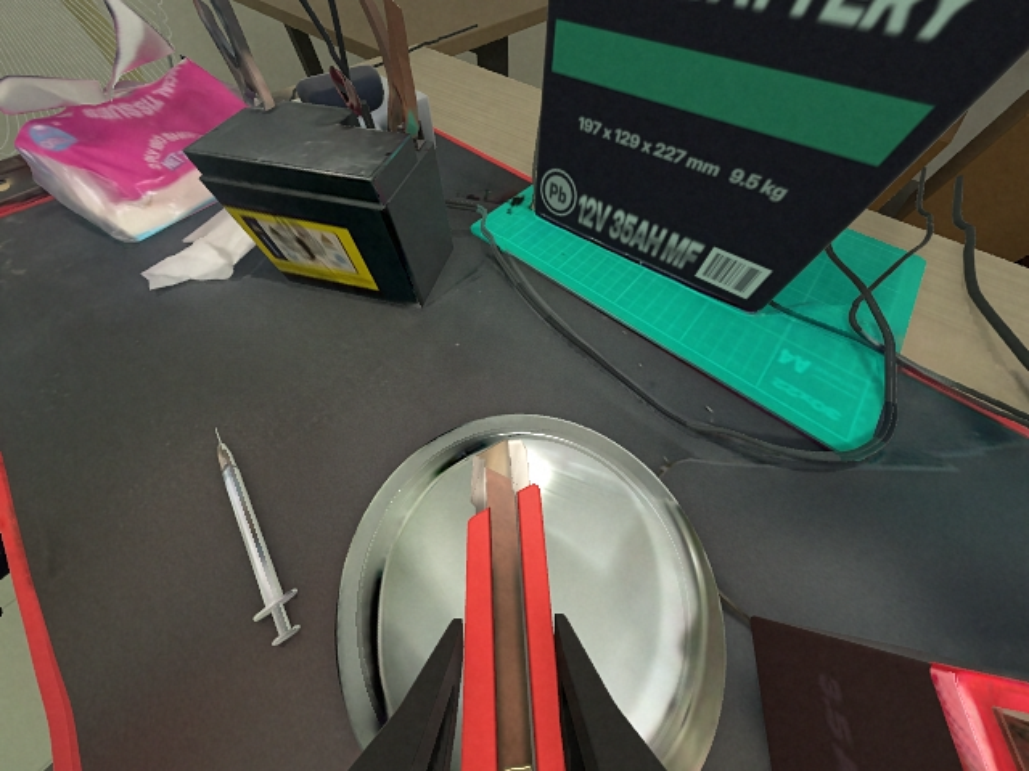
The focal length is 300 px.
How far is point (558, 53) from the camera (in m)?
0.17
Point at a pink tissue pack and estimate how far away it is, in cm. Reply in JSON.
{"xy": [135, 166], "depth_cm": 24.8}
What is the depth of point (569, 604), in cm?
13.5
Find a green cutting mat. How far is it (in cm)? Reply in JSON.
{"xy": [795, 379], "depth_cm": 18.7}
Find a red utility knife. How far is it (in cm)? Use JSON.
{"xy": [521, 722], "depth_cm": 8.8}
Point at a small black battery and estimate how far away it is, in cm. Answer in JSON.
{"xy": [378, 217], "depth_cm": 15.7}
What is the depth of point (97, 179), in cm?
23.6
